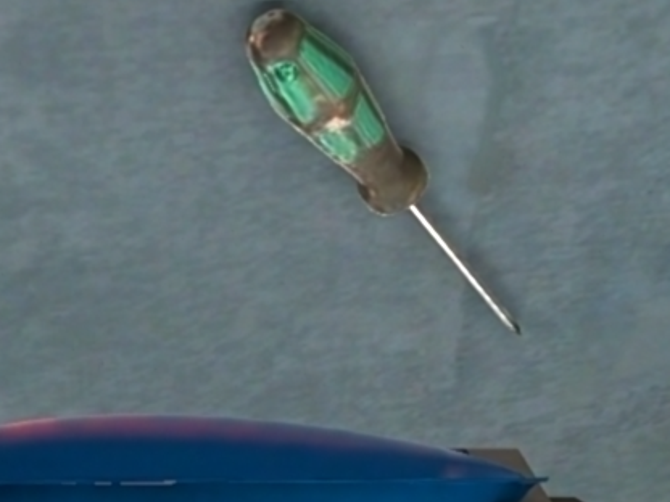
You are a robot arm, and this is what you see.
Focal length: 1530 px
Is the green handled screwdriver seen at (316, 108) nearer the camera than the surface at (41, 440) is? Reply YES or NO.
NO
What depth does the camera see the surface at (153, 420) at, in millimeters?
133 mm
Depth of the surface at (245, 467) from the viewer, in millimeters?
129 mm
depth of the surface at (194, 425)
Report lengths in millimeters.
133 mm
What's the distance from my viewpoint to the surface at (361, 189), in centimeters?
48.3 cm
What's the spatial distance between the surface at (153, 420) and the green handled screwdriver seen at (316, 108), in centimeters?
31.1 cm
